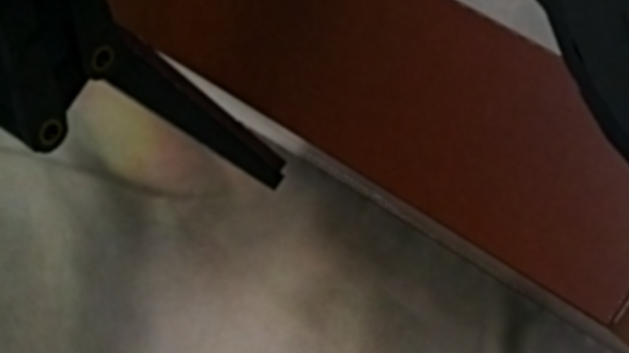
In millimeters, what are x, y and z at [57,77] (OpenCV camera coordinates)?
(-56, -22, 621)

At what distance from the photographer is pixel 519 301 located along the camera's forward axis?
67.8cm

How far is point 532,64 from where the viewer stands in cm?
63.7

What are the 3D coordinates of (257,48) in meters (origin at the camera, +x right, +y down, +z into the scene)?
(-0.014, -0.031, 0.678)

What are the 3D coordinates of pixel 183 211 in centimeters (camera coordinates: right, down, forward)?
(-3.3, 0.9, 73.0)

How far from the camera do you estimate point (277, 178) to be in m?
0.684

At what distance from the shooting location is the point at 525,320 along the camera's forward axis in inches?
26.55

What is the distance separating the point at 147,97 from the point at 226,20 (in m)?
0.051

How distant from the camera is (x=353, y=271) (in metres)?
0.704

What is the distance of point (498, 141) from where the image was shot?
633mm

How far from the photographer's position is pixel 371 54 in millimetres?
661

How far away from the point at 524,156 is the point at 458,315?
6.7 centimetres

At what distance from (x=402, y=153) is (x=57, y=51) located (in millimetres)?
82

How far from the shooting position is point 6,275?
67.8 cm

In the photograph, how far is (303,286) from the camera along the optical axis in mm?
706
